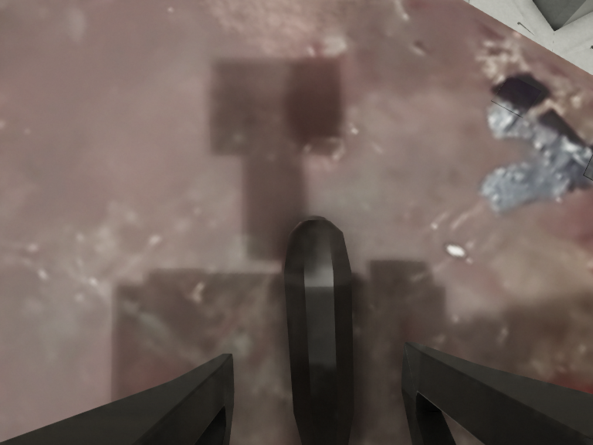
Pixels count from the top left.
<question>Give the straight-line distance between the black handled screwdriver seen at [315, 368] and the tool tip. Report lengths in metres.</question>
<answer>0.008 m</answer>
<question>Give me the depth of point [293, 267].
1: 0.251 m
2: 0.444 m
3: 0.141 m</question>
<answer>3</answer>
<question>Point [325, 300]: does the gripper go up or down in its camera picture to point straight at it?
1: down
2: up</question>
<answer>2</answer>
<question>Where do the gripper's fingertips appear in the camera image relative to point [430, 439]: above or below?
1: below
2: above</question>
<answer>2</answer>
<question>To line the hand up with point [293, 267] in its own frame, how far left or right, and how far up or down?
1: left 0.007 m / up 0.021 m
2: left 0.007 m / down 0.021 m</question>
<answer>1</answer>
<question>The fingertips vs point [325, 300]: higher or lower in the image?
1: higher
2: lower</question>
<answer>2</answer>
